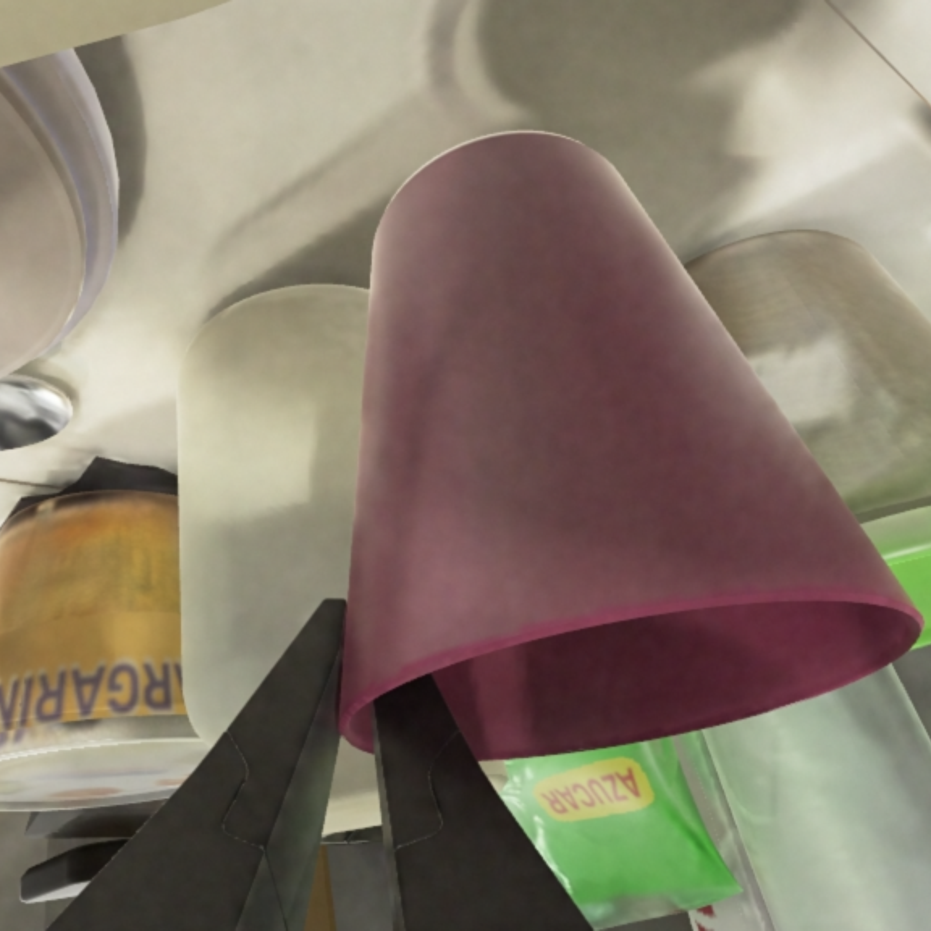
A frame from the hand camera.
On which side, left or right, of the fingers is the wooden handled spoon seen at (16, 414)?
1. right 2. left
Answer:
2.
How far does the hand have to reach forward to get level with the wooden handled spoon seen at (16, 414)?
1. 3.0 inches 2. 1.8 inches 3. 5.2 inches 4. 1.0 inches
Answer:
3.
